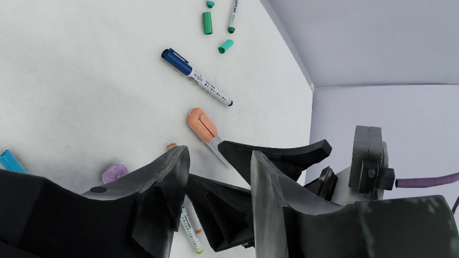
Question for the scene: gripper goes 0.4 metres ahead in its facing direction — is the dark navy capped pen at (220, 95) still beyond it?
no
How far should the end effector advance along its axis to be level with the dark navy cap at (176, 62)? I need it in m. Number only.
0.153
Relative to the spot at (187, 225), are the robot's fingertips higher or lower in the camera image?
higher
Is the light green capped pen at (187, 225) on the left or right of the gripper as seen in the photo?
left
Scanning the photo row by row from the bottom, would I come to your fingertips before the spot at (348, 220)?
no
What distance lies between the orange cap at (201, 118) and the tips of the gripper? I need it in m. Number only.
0.168
